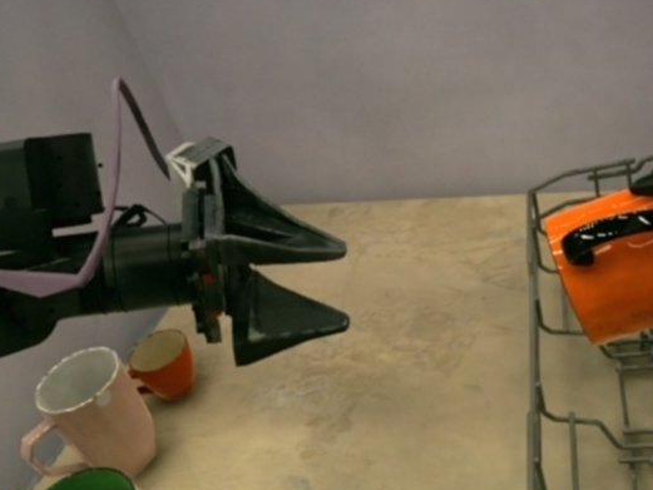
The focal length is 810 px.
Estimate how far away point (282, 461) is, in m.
0.736
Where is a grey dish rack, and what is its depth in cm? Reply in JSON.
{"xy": [539, 486], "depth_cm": 54.0}
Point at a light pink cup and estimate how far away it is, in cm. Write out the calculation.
Pixel: (115, 427)
Endpoints: (40, 412), (149, 412)
Apparent size = 149 - 40 = 109 px
Real size ≈ 10.4 cm
Distance = focal length * real size / apparent size = 810 * 10.4 / 109 = 77.3 cm
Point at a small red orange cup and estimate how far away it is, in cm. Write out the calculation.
Pixel: (167, 369)
Endpoints: (127, 364), (194, 364)
Apparent size = 194 - 127 = 67 px
Real size ≈ 6.8 cm
Distance = focal length * real size / apparent size = 810 * 6.8 / 67 = 82.2 cm
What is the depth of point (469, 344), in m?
0.776
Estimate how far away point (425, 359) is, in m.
0.780
